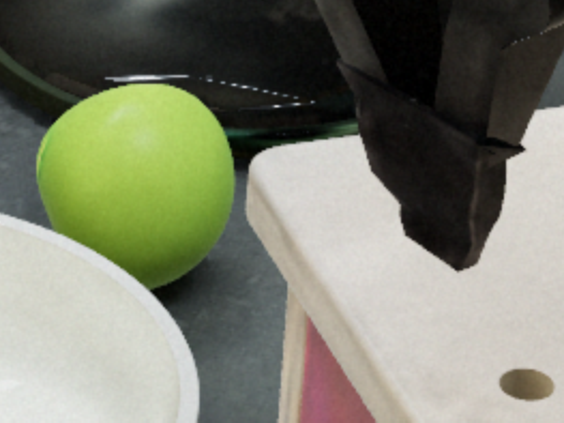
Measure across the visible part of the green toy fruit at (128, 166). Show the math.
Actual size ≈ 3.8 cm
Opposite edges: (56, 121), (224, 226)
Size in the image = √((224 − 56)² + (226 − 121)²) = 198 px
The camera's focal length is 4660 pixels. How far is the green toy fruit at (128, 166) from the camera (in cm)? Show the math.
Depth = focal length × actual size / size in the image = 4660 × 3.8 / 198 = 89.4 cm
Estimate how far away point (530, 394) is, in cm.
71.1
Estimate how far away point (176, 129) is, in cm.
89.7
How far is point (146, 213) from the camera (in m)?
0.892
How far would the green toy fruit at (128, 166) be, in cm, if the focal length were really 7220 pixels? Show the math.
Depth = focal length × actual size / size in the image = 7220 × 3.8 / 198 = 138.6 cm
